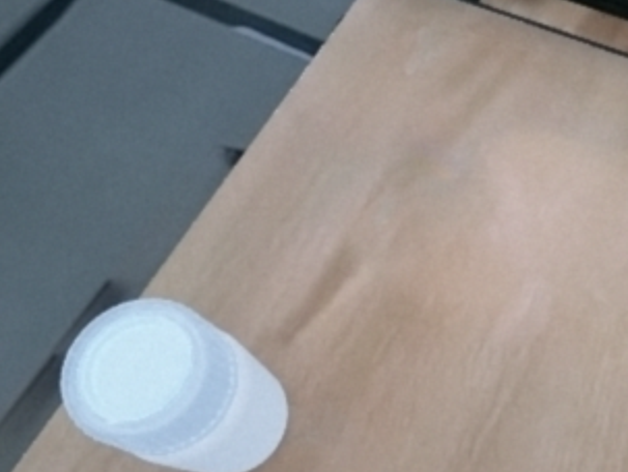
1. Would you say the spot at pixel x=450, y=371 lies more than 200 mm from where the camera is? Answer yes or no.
no
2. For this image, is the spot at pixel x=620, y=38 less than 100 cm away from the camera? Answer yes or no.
yes
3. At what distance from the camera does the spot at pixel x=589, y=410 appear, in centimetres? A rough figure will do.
15 cm
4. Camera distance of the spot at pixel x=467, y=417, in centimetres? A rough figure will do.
16 cm
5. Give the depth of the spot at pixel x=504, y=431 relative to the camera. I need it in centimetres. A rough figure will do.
15 cm
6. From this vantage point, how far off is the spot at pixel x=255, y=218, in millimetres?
207 mm
